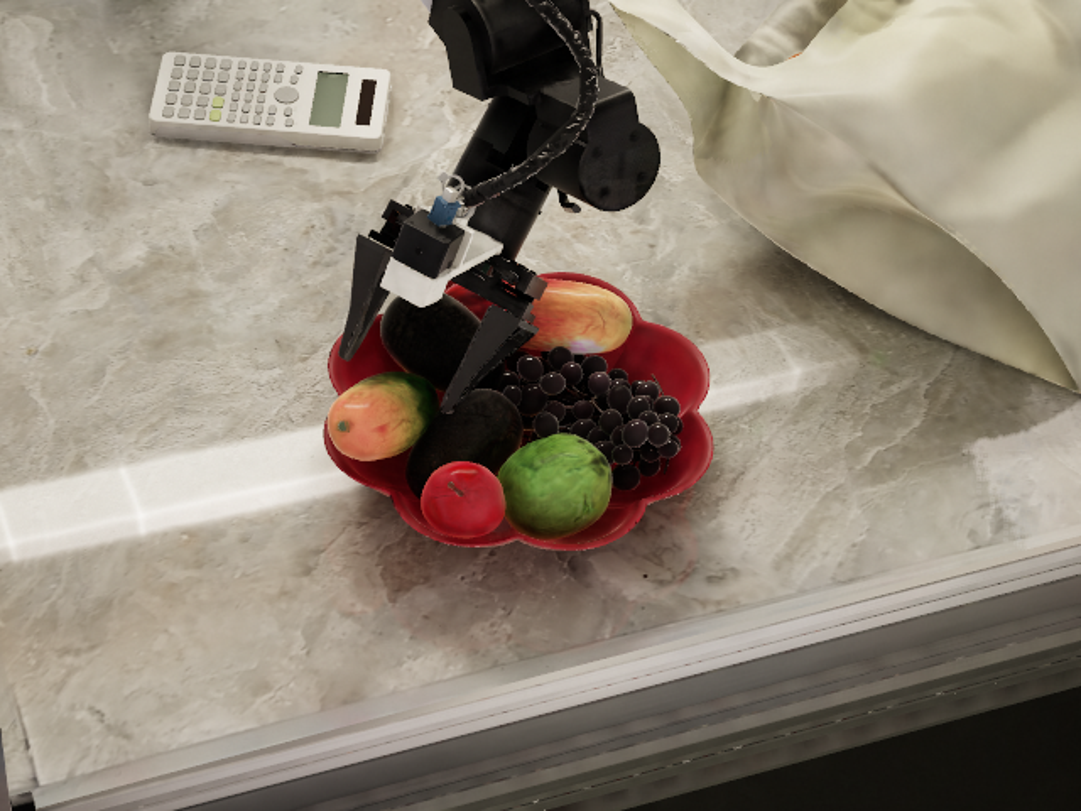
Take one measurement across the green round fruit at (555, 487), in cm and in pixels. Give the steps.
True span ≈ 6.3 cm
Edges: (539, 439), (571, 535)
Apparent span = √((571 - 539)² + (535 - 439)²) = 101 px
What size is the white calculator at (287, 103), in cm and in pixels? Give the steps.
True span ≈ 16.7 cm
Edges: (153, 93), (386, 112)
Apparent span = √((386 - 153)² + (112 - 93)²) = 234 px
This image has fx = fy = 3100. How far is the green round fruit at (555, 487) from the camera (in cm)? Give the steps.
Depth = focal length · true span / apparent span = 3100 · 6.3 / 101 = 193.4 cm
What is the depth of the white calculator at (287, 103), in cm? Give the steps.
Depth = focal length · true span / apparent span = 3100 · 16.7 / 234 = 221.2 cm
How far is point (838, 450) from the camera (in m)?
2.026
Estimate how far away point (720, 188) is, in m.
2.111
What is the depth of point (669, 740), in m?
1.942
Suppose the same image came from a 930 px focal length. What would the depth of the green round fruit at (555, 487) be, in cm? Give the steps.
Depth = focal length · true span / apparent span = 930 · 6.3 / 101 = 58.0 cm
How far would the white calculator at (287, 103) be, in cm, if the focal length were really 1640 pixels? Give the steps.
Depth = focal length · true span / apparent span = 1640 · 16.7 / 234 = 117.0 cm
